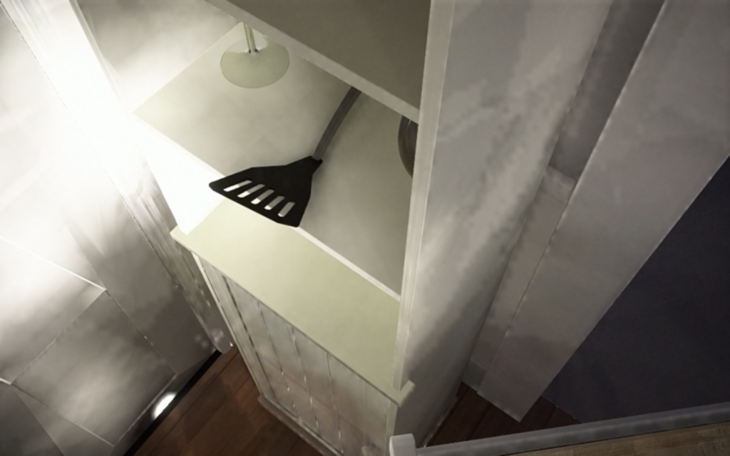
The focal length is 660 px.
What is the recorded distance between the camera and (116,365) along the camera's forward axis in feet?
4.403

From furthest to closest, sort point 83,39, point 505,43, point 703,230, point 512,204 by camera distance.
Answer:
point 703,230 → point 83,39 → point 512,204 → point 505,43

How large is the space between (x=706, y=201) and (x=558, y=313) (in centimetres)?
107.3

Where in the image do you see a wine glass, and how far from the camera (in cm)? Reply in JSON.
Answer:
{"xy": [256, 52], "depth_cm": 70.2}

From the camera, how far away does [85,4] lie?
0.568 m

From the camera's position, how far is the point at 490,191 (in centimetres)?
58.4

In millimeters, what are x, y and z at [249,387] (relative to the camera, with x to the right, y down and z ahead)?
(-291, 400, 1664)

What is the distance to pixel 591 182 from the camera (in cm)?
80.9

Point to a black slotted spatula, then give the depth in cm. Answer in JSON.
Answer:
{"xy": [289, 186], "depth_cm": 59.2}

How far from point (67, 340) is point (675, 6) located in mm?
1056

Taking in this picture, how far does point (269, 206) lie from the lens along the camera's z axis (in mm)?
625

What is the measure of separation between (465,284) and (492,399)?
939mm

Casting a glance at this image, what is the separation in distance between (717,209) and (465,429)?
3.228 feet

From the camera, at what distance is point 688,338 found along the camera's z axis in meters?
1.708

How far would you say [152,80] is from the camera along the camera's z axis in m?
0.686

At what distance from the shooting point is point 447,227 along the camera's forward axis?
519 millimetres

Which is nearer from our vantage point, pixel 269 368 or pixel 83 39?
pixel 83 39

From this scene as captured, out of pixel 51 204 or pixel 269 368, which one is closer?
pixel 51 204

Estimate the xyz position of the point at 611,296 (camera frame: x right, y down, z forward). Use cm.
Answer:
(35.8, 9.9, 96.5)
